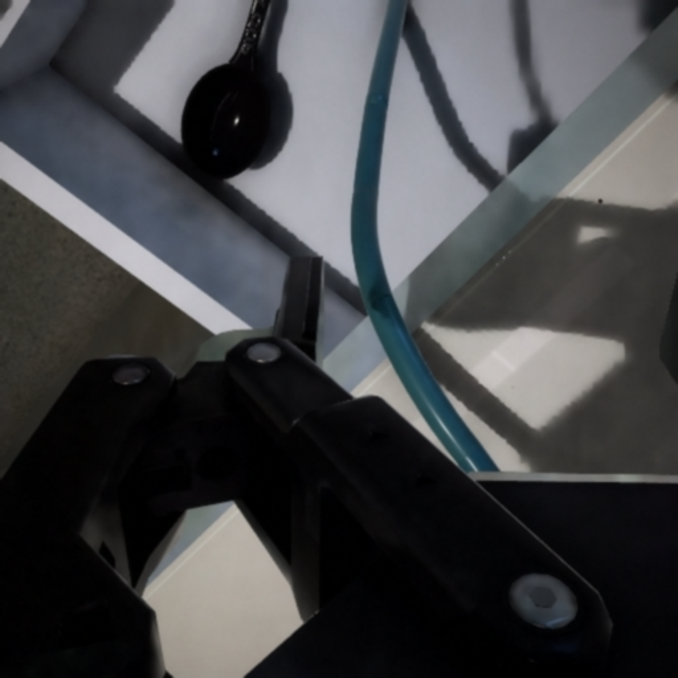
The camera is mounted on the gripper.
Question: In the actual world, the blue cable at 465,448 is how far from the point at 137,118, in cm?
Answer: Approximately 23.9 centimeters.

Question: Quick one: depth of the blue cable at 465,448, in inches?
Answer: Approximately 8.4 inches.

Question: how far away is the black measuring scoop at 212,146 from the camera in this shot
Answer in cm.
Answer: Approximately 36.6 centimeters.

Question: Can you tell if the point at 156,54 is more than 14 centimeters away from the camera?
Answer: Yes.

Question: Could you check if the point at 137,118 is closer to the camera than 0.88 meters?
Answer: Yes.

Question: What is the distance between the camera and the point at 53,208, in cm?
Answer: Approximately 29.5 centimeters.

